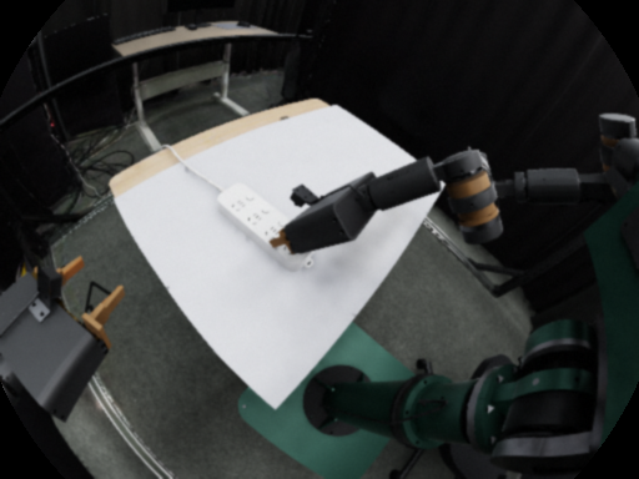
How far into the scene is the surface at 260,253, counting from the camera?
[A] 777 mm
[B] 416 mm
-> B
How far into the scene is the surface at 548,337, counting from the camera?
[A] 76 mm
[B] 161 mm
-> B
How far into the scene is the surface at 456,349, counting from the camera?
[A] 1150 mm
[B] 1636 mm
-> A
